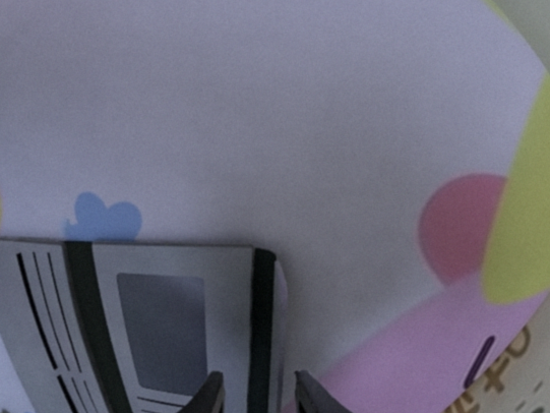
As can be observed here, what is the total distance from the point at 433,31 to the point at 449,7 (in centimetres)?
2.0

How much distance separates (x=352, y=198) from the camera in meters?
0.152

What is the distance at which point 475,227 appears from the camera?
0.159m

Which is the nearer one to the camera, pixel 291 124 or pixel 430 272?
pixel 291 124

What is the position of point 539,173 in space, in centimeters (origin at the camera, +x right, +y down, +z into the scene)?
(16.7, -2.4, 15.5)

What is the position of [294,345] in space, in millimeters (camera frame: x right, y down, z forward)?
(12, 78, 169)

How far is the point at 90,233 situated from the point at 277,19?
14.0 centimetres

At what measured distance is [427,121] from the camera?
5.70 inches

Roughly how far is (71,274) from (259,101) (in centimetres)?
13.5

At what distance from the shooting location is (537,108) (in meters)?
0.145

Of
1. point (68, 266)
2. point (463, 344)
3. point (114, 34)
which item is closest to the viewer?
point (114, 34)

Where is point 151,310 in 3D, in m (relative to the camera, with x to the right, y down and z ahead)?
(-0.064, 0.054, 0.152)

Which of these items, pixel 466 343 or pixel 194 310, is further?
pixel 466 343

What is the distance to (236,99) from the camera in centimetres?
13.8

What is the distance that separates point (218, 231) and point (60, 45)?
0.129 metres

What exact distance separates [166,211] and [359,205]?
93 millimetres

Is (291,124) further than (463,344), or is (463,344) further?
(463,344)

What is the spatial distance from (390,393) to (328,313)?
88 millimetres

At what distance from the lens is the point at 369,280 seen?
16.2 centimetres

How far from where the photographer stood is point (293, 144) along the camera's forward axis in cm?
14.4

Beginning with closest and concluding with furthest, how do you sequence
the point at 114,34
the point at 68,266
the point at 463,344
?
1. the point at 114,34
2. the point at 68,266
3. the point at 463,344

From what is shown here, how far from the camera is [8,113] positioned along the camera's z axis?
0.129 m

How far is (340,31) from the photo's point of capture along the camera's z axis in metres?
0.133
